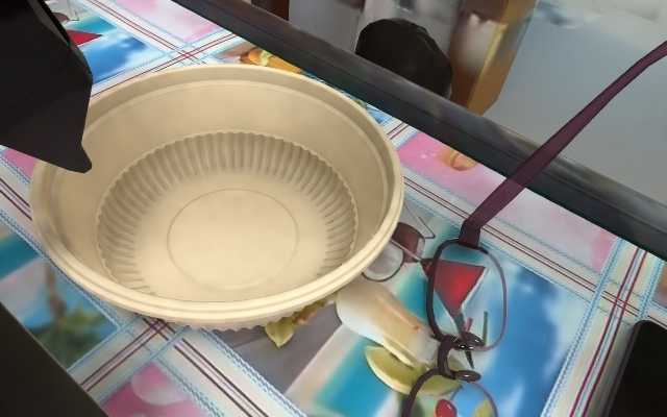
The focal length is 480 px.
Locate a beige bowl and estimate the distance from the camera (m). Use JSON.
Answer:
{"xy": [229, 205], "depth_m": 0.245}

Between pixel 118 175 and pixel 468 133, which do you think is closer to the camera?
pixel 118 175

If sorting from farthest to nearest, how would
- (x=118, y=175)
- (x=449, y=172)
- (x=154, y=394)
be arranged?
1. (x=449, y=172)
2. (x=118, y=175)
3. (x=154, y=394)

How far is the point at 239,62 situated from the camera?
340 mm

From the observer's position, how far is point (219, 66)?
242 mm

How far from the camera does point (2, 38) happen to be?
0.07 m

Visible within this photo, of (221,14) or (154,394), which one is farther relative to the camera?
(221,14)

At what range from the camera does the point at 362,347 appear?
20.2 cm

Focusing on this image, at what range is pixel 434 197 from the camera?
26.8cm

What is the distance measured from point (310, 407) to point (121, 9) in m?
0.33

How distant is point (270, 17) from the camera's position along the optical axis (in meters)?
0.37

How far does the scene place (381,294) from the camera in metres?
0.22

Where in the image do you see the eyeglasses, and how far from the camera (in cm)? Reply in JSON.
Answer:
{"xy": [441, 394], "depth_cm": 19.0}

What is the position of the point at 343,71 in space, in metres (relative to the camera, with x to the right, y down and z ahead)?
(0.007, -0.093, 0.327)

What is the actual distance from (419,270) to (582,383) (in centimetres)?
8.2

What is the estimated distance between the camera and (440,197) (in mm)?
269

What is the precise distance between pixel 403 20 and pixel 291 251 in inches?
47.27

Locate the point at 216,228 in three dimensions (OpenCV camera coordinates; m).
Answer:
(-0.057, 0.010, 0.234)

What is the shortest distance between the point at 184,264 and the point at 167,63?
17.3cm
